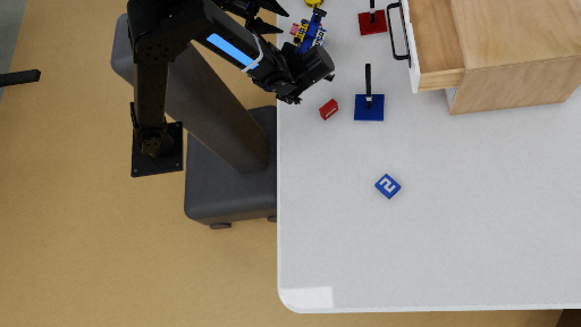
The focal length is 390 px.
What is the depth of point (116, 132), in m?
2.117
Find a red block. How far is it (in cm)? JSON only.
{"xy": [328, 108], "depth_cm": 101.1}
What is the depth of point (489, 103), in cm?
92.6
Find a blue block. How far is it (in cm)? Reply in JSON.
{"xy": [392, 186], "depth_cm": 92.5}
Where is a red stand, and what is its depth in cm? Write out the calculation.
Pixel: (372, 23)
Edges: (369, 5), (374, 33)
Apparent size = √((374 − 369)² + (33 − 5)²) = 28 px
Actual size ≈ 8.1 cm
Depth = focal length × actual size / apparent size = 390 × 8.1 / 28 = 112.8 cm
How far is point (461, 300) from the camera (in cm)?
82.7
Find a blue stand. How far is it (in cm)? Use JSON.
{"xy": [367, 108], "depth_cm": 102.1}
